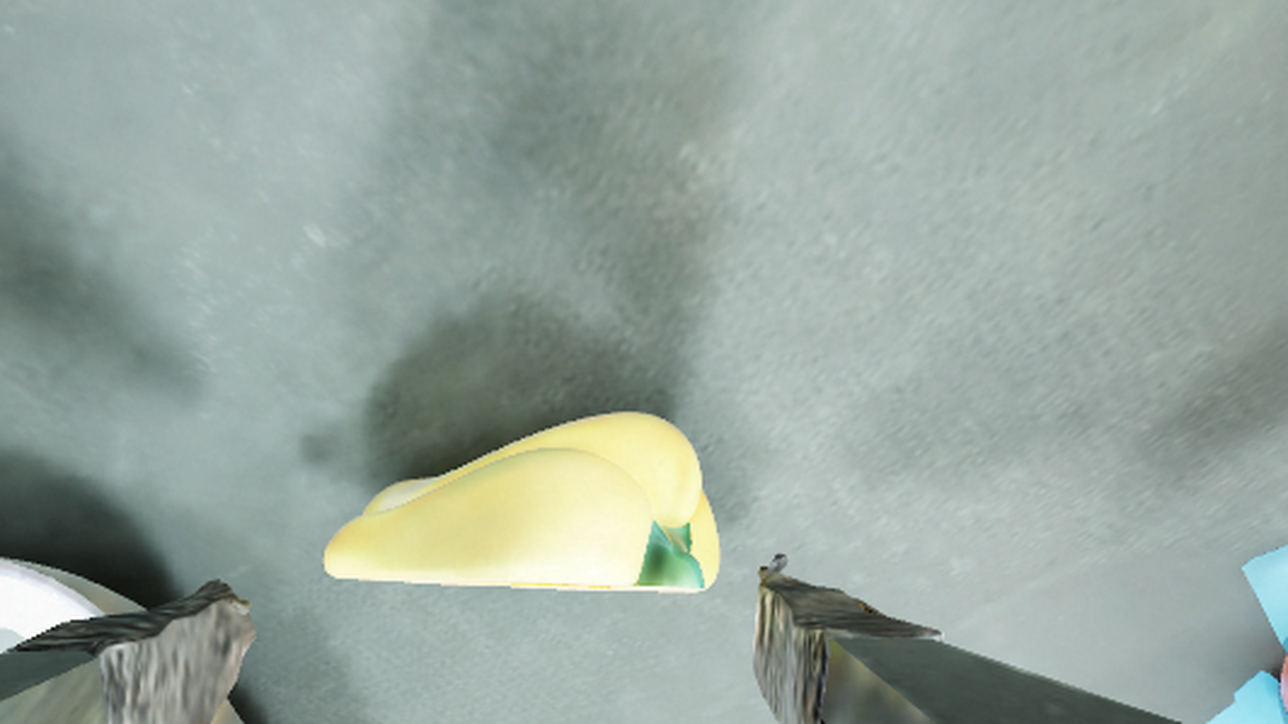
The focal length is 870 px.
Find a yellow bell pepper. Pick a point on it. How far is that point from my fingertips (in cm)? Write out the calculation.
Where the fingertips would meet: pixel (500, 604), depth ≈ 12.1 cm
Yellow bell pepper: pixel (640, 492), depth ≈ 11.6 cm
Forward = object depth − fingertip depth = 11.6 − 12.1 = -0.5 cm
Right of the fingertips ≈ 1.9 cm
Down from the fingertips ≈ -1.6 cm
Straight-line distance = √(forward² + right² + down²) = √((-0.5)² + 1.9² + (-1.6)²) = 2.5 cm
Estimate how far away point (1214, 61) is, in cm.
10.3
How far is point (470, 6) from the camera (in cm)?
10.1
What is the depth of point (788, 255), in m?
0.122
